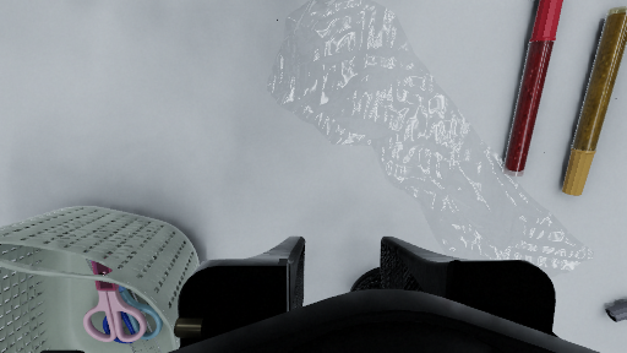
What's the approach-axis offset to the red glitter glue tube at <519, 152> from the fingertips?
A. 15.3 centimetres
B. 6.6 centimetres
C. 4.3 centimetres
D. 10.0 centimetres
D
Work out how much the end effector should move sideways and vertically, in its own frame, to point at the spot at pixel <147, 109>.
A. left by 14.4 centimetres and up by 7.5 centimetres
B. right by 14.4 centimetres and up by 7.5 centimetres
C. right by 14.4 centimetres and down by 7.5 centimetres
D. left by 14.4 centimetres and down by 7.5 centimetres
A
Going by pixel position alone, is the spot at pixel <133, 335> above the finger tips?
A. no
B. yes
A
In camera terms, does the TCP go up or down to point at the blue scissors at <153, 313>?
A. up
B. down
B
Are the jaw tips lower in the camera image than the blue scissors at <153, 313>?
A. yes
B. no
B
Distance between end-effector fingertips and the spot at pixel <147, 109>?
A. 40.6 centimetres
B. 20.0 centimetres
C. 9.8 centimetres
B
